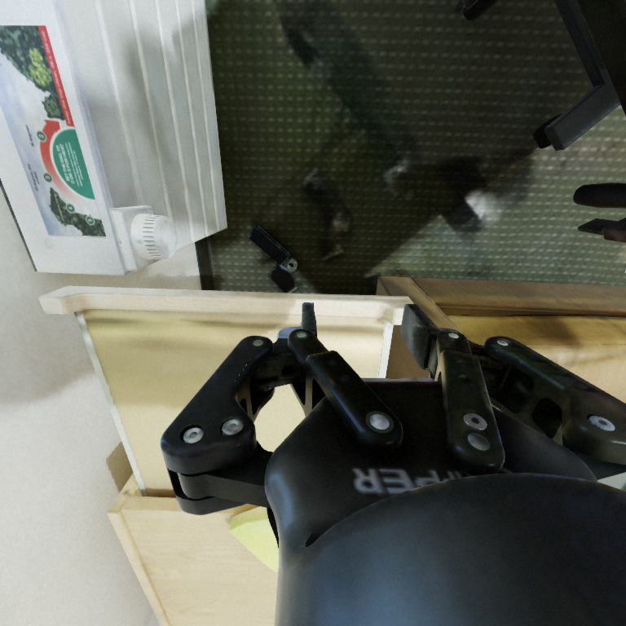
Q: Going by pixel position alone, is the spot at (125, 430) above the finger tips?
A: no
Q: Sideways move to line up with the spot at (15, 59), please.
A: left 0.327 m
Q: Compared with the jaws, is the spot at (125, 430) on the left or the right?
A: left
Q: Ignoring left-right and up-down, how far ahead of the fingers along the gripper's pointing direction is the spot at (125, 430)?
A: ~0.125 m
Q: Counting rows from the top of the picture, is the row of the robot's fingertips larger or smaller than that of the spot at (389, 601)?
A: smaller
